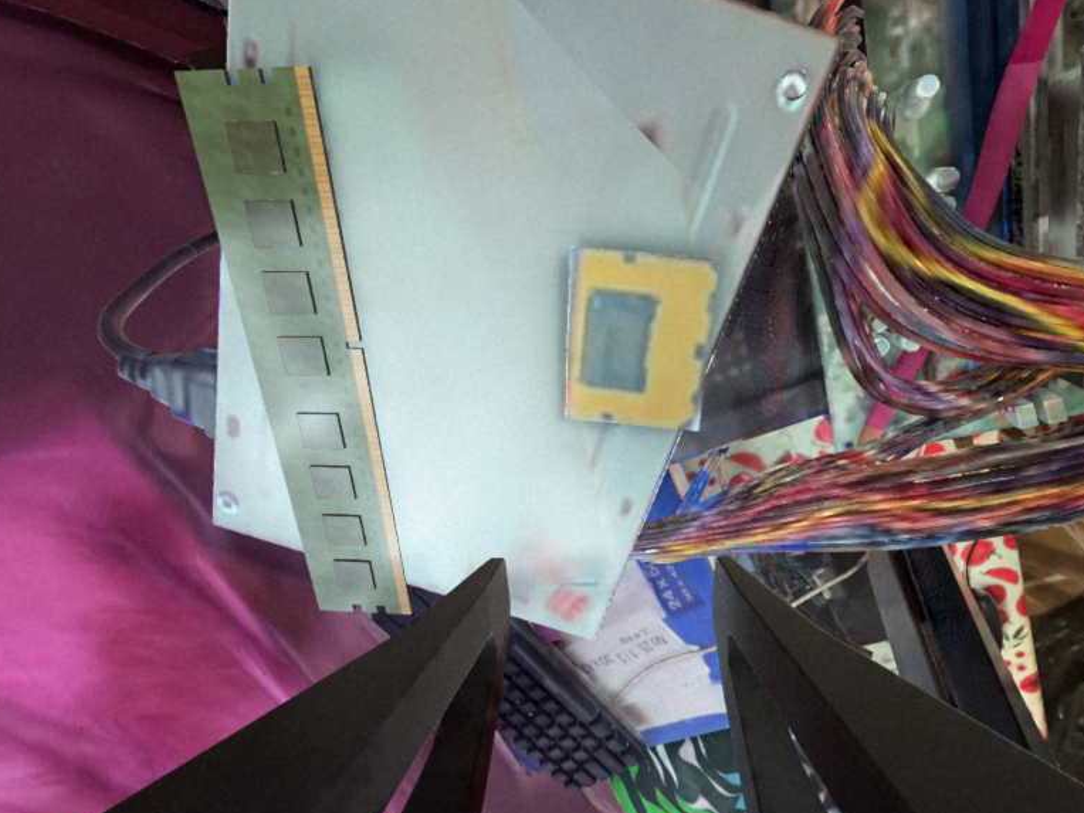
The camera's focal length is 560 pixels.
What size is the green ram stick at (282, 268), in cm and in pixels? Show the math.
Physical size ≈ 13.0 cm
Edges: (242, 68), (351, 611)
Size in the image = sqrt((351 - 242)^2 + (611 - 68)^2) = 554 px
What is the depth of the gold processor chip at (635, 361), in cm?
12.0
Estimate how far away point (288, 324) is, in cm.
12.6
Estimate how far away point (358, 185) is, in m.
0.114
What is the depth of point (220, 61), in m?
0.382
